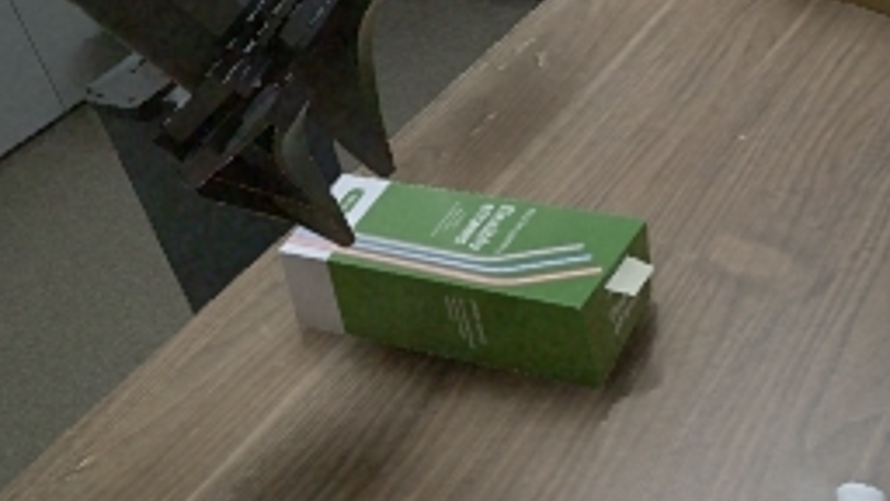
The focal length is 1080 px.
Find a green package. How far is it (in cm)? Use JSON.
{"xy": [547, 304], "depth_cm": 51.1}
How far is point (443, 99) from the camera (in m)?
0.804
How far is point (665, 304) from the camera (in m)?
0.574
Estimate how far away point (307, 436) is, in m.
0.558
